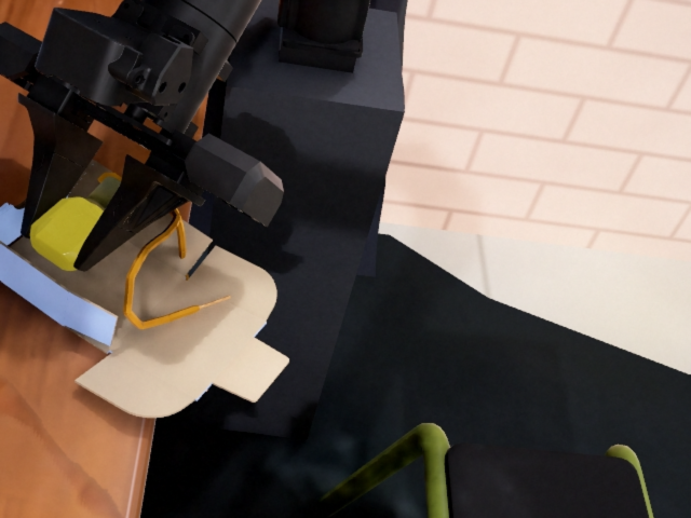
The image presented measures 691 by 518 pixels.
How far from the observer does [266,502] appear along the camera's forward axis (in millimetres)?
1007

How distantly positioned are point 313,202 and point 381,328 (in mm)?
454

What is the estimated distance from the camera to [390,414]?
111.5cm

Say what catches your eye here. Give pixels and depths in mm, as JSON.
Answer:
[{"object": "small yellow block", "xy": [61, 248], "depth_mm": 501}]

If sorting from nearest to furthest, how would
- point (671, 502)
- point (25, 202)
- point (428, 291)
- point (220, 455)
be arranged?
point (25, 202), point (220, 455), point (671, 502), point (428, 291)

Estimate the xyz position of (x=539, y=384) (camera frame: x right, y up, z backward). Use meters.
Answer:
(0.254, -0.165, -1.183)

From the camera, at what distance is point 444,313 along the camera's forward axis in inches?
49.03

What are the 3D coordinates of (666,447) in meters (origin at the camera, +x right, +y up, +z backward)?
(0.411, -0.241, -1.157)

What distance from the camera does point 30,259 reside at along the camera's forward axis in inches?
21.01

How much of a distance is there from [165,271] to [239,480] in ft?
1.729

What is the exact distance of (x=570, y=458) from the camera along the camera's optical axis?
0.780 m

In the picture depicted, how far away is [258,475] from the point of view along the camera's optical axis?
1.028 metres

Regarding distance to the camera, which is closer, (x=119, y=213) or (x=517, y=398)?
(x=119, y=213)

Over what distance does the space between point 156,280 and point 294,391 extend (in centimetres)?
47.3

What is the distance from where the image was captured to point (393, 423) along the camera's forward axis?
110.7 cm

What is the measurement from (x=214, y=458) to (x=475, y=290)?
0.460 m

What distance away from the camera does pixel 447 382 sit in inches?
45.99

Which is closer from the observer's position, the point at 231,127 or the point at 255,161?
the point at 255,161
